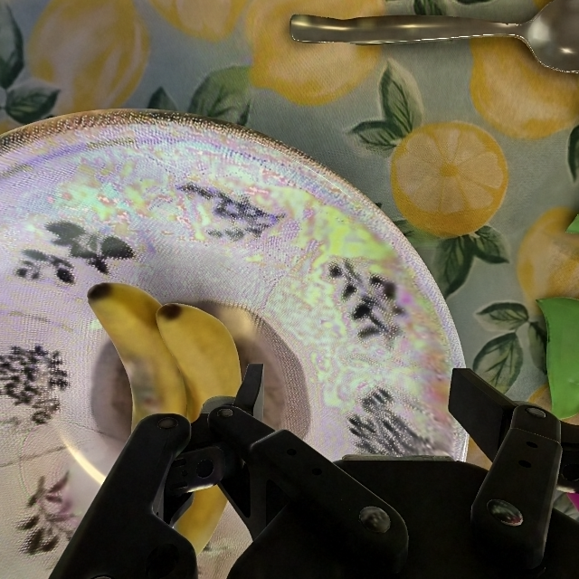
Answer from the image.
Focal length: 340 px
Pixel (x=219, y=461) from the silver spoon at (x=557, y=39), distance in meters?
0.299
Compute the norm of the vector from pixel (x=555, y=501) to pixel (x=526, y=24). [meters]
0.340
Could you tell me how far apart pixel (x=328, y=13) and pixel (x=28, y=446) really are in meters?
0.343
What distance separates pixel (x=272, y=114) from pixel (x=361, y=56) in meters?
0.064
is pixel (x=526, y=24) closer than 0.12 m to the camera
True or false?
False.
Where along the depth axis is the silver spoon at (x=557, y=39), counting from the camera in meters?
0.211
Estimate the camera's range to pixel (x=361, y=56). [meters]
0.209
